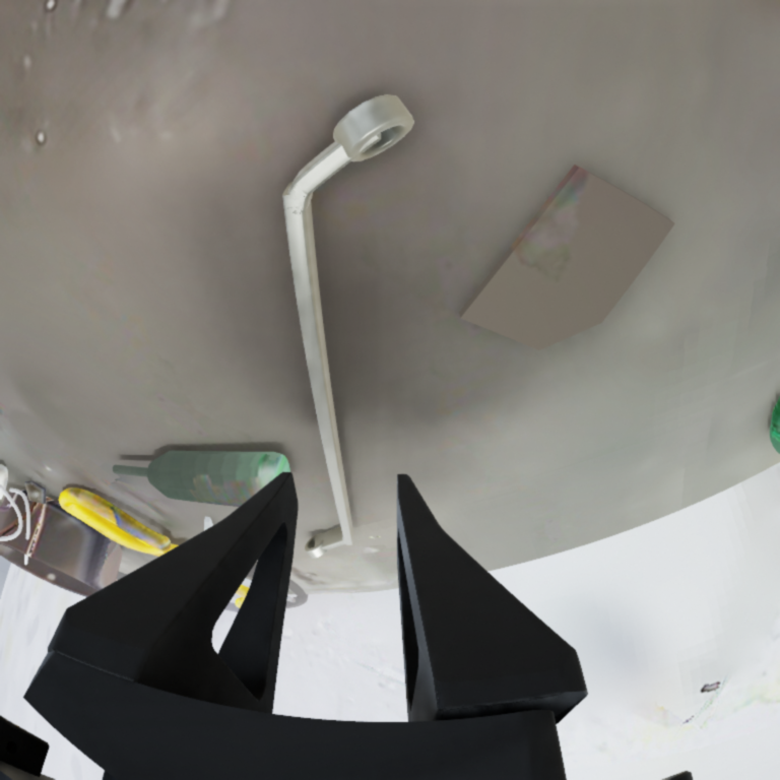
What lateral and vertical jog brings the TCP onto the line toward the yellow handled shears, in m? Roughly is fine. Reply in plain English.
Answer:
Needs 0.12 m to the left and 0.09 m down to point at the yellow handled shears.
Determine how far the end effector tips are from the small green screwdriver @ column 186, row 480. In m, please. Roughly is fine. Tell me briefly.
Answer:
Around 0.07 m, I'd say.
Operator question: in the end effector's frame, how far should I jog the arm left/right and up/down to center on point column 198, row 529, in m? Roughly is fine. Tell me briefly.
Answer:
You'd move 0.10 m to the left and 0.09 m down.
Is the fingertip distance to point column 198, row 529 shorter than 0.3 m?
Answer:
yes
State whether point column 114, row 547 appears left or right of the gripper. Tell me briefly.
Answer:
For point column 114, row 547, it's left.
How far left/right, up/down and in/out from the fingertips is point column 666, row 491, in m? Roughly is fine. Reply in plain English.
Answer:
Estimate: 0.16 m to the right, 0.05 m down and 0.04 m forward.
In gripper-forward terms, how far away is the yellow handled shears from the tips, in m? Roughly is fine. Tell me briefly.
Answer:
0.04 m in the pointing direction.
